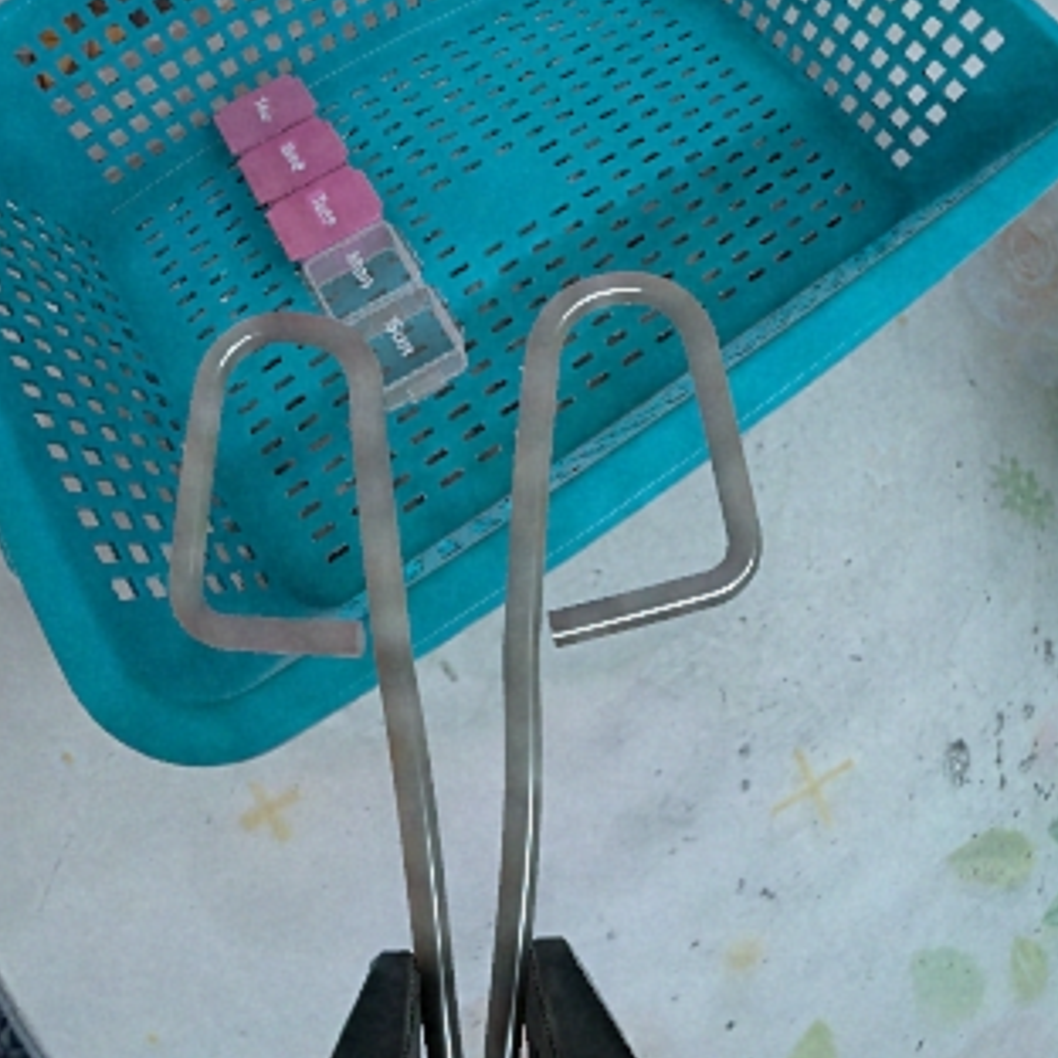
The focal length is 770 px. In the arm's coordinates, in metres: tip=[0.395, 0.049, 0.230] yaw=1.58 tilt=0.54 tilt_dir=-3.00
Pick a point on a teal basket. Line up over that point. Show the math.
Teal basket: pixel (1, 147)
Spot straight below the gripper: (499, 779)
Offset right in the image: about -0.170 m
Offset up in the image: about 0.223 m
Image right, in the arm's axes = (cos(yaw), sin(yaw)) = (cos(1.58), sin(1.58)) = (-0.009, 1.000)
Image up, in the arm's axes = (-sin(yaw), cos(yaw)) = (-1.000, -0.009)
Move = offset right * image right + offset up * image up = -0.170 * (-0.009, 1.000) + 0.223 * (-1.000, -0.009) = (-0.221, -0.172) m
Goal = tip + move = (0.395, 0.049) + (-0.221, -0.172) = (0.174, -0.123) m
Length of the move = sqrt((-0.221)^2 + (-0.172)^2) = 0.280 m
Already lined up (within 0.02 m)? 0.280 >= 0.02, so no
